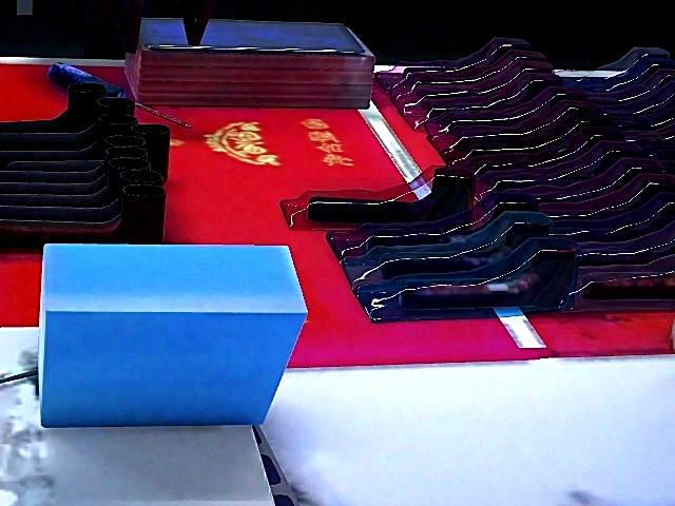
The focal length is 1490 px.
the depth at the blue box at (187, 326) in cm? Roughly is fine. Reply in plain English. The camera is 83 cm from the blue box at (187, 326).
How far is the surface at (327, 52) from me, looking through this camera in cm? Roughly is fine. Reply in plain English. About 146 cm from the camera.
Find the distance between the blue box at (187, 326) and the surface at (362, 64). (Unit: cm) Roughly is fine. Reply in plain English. Around 68 cm.
